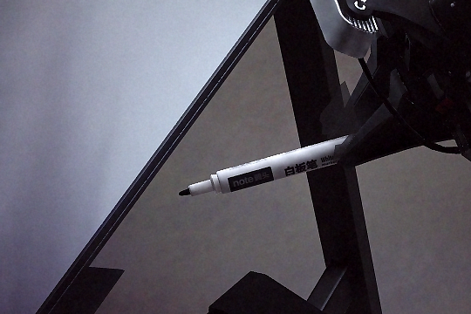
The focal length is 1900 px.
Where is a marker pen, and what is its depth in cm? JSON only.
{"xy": [303, 160], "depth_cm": 119.7}
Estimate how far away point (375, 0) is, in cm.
111.7
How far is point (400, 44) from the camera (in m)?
1.186
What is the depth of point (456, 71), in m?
1.149
